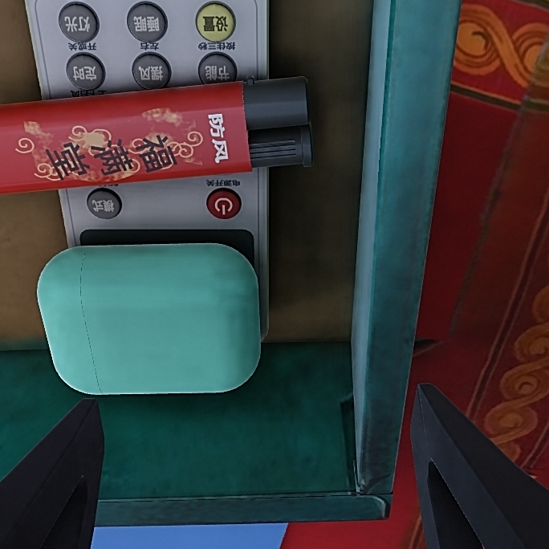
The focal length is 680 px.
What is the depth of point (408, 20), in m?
0.12
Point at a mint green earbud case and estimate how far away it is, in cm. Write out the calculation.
Position in the image: (193, 306)
Edge pixels: (43, 321), (259, 316)
Size in the image = √((259 − 43)² + (321 − 316)²) = 216 px
Physical size ≈ 5.4 cm
Depth = focal length × physical size ÷ size in the image = 680 × 5.4 ÷ 216 = 17.0 cm
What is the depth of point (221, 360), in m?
0.17
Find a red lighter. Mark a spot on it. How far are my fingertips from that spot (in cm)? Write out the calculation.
Where the fingertips would meet: pixel (257, 413), depth ≈ 13.9 cm
Red lighter: pixel (67, 134), depth ≈ 15.3 cm
Ahead = object depth − fingertip depth = 15.3 − 13.9 = 1.4 cm
Right of the fingertips ≈ -4.2 cm
Down from the fingertips ≈ -5.9 cm
Total distance = √(ahead² + right² + down²) = √(1.4² + (-4.2)² + (-5.9)²) = 7.4 cm
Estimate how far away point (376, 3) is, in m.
0.15
